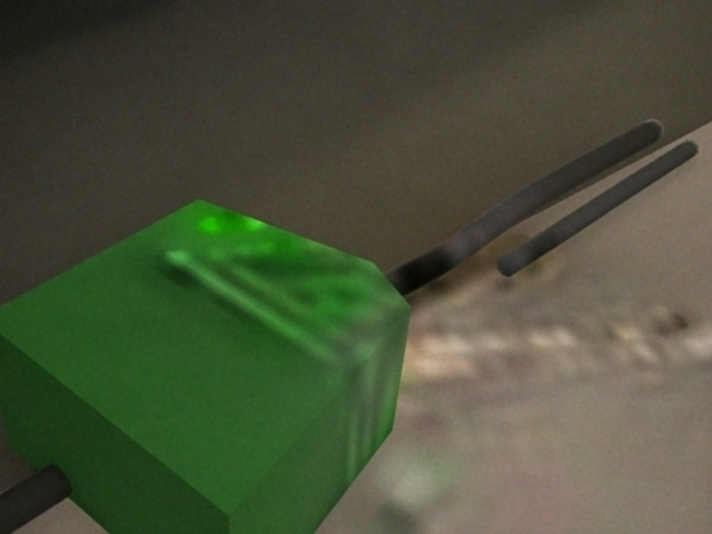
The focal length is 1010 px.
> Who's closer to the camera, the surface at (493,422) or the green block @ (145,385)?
green block @ (145,385)
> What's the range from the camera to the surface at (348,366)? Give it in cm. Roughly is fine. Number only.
19
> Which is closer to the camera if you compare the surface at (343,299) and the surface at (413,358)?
surface at (343,299)
